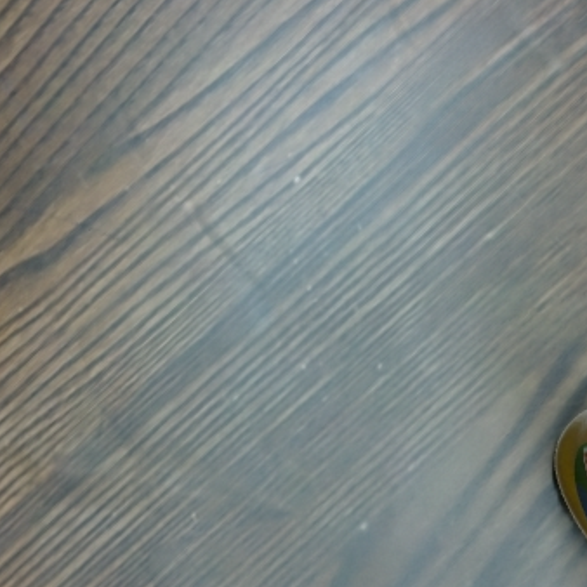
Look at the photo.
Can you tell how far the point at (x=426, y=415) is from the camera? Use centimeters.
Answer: 33.9 cm.
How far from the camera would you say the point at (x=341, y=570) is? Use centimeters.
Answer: 33.1 cm.
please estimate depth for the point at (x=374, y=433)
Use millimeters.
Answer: 338 mm.
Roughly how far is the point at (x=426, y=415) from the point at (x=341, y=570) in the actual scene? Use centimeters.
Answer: 6.2 cm.
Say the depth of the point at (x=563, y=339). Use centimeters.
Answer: 34.2 cm.
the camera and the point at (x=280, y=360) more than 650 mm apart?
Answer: No.
